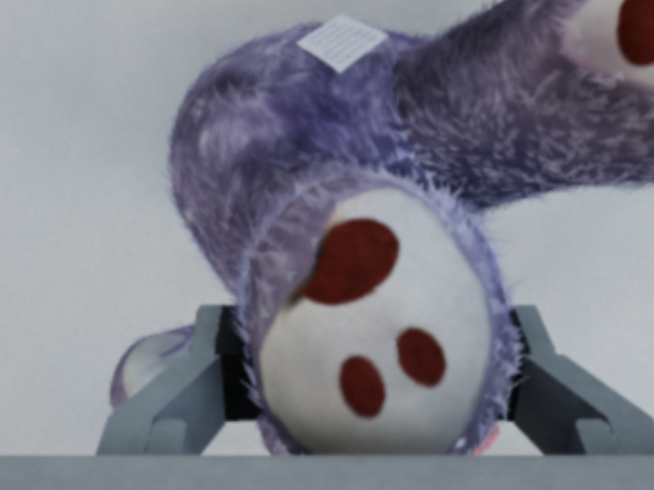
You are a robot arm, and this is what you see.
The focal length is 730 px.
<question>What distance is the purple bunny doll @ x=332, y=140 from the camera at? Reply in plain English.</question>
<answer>Looks like 20.6 centimeters.</answer>
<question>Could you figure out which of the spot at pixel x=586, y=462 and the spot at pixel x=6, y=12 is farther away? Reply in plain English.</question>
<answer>It's the spot at pixel x=6, y=12.</answer>
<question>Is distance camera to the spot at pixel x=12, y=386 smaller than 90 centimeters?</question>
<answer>Yes</answer>
